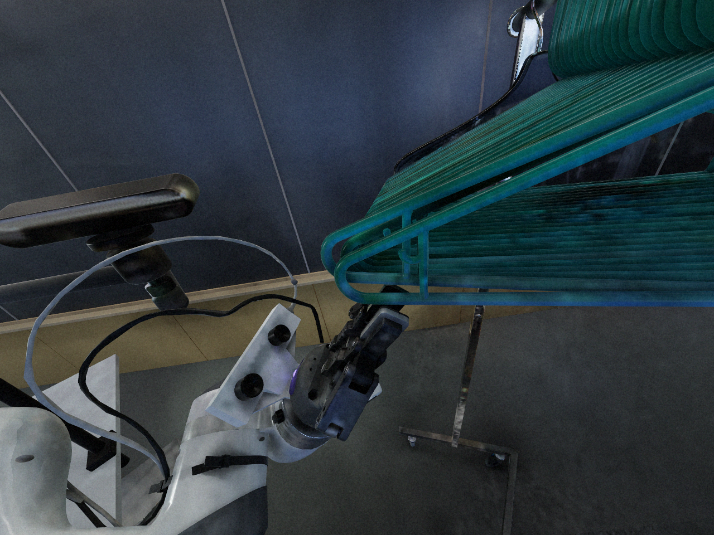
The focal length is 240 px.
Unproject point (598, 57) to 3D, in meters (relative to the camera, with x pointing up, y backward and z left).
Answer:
(0.159, -0.178, -0.183)

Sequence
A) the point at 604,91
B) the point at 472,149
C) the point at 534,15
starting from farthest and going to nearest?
the point at 534,15
the point at 472,149
the point at 604,91

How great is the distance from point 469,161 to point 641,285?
5.17 inches

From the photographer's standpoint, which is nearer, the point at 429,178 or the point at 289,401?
the point at 429,178

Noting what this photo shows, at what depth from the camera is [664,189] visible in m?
0.240

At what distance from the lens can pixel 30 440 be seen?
0.790ft

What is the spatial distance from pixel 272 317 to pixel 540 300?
0.268 m

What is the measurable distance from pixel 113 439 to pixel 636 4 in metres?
0.518

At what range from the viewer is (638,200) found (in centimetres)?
22.9

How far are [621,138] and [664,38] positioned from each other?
0.096 meters

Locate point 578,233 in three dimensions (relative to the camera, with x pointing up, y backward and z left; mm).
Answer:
(29, -200, -189)

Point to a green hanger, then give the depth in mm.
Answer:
(539, 174), 111 mm

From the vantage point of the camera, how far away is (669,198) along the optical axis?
0.730ft

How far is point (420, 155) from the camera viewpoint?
39.3 centimetres

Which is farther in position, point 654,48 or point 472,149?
point 472,149

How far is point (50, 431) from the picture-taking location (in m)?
0.260

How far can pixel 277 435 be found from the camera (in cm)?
28.8

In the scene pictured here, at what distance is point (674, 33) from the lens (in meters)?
0.122
